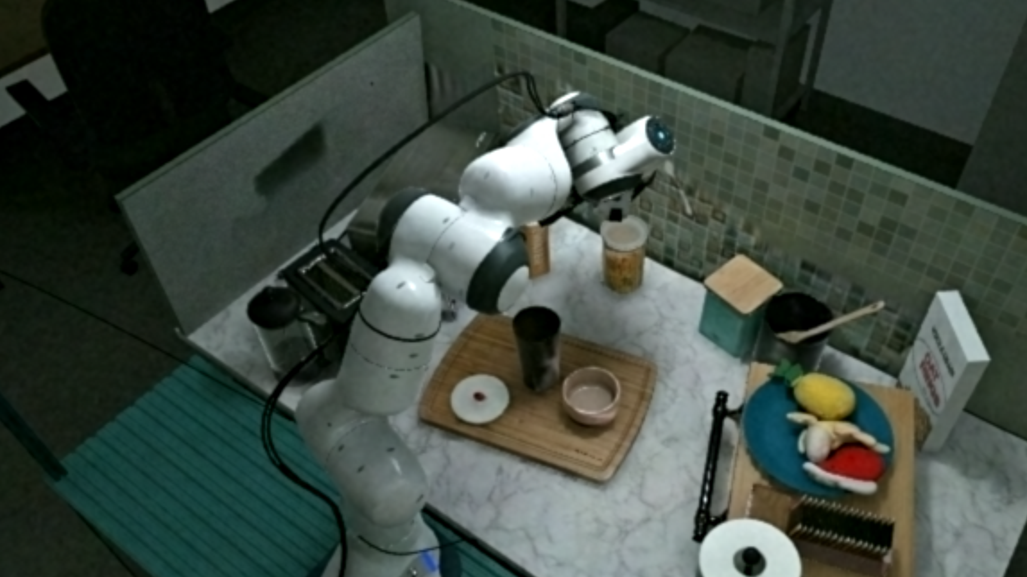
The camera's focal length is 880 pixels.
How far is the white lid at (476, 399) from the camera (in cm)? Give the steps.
True size ≈ 11.1 cm
Opposite edges: (452, 399), (509, 399)
Size in the image = 509 - 452 = 57 px
Distance from the camera = focal length × true size / size in the image = 880 × 11.1 / 57 = 171.4 cm
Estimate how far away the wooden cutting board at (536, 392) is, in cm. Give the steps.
True size ≈ 43.1 cm
Opposite edges: (441, 361), (641, 427)
Size in the image = √((641 - 441)² + (427 - 361)²) = 211 px
Distance from the camera = focal length × true size / size in the image = 880 × 43.1 / 211 = 179.8 cm
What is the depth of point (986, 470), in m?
1.633
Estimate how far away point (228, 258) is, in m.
1.844
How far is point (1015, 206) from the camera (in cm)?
300.7
